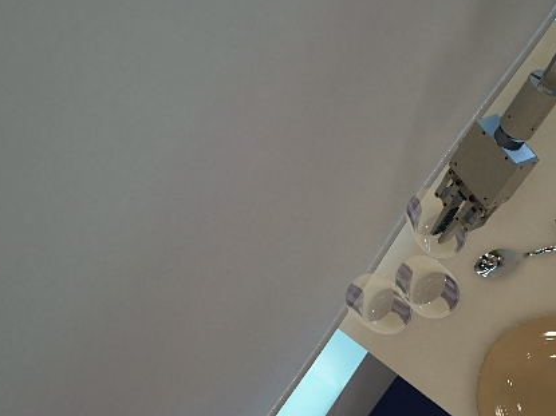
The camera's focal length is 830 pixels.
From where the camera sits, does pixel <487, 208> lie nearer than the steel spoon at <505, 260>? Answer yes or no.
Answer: yes
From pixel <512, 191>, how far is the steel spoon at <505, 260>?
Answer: roughly 23.1 centimetres
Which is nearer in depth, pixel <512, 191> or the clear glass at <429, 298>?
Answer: pixel <512, 191>
